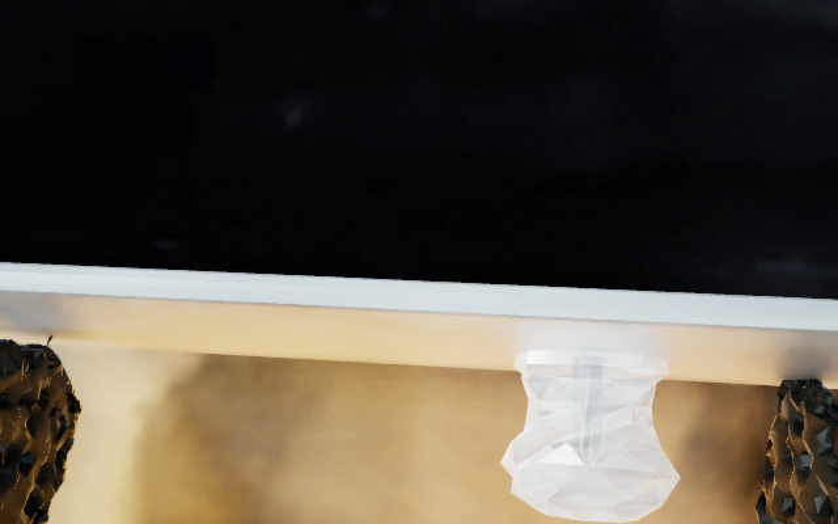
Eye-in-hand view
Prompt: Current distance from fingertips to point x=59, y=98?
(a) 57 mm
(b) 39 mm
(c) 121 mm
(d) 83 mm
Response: a

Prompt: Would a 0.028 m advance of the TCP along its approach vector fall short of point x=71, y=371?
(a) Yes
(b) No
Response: b

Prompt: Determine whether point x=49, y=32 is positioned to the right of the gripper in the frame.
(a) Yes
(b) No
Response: b

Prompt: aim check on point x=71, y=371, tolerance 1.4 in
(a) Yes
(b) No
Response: b

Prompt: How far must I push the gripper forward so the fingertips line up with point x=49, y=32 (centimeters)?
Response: 1.5 cm

